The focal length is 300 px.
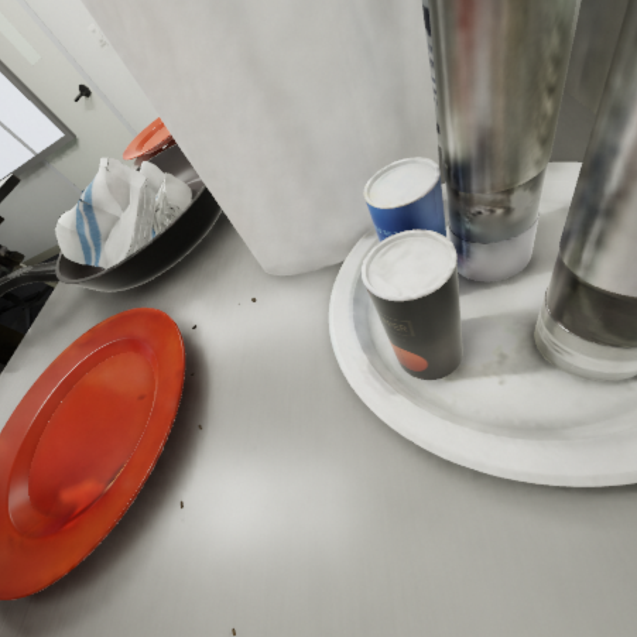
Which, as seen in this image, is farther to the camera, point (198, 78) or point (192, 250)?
point (192, 250)

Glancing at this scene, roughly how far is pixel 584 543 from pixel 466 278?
0.155 meters

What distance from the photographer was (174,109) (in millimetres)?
195

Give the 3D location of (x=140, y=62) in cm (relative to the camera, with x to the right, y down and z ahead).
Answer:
(-10.7, -15.3, 17.8)

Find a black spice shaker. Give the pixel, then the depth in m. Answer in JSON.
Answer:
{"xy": [413, 319], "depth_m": 0.141}

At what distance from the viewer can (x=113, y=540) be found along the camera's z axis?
22.4 centimetres

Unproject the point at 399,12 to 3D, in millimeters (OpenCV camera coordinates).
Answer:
(48, -183, 184)

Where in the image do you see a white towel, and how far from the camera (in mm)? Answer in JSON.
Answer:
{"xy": [112, 215], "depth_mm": 398}

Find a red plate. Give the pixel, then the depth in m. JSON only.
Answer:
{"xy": [91, 421], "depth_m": 0.299}

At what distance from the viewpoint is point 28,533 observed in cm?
24.2

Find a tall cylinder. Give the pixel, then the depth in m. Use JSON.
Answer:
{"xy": [489, 197], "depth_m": 0.164}

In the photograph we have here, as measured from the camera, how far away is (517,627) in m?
0.131

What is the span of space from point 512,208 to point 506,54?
0.074m

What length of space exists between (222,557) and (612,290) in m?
0.242

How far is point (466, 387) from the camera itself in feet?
0.613

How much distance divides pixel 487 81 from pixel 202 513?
11.24 inches

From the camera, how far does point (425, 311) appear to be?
0.136 meters

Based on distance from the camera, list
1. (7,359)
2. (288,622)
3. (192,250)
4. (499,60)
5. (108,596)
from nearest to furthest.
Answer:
1. (499,60)
2. (288,622)
3. (108,596)
4. (192,250)
5. (7,359)

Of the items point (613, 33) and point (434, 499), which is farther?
point (613, 33)

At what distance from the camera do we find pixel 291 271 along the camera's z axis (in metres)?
0.302

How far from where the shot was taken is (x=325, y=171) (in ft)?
0.721
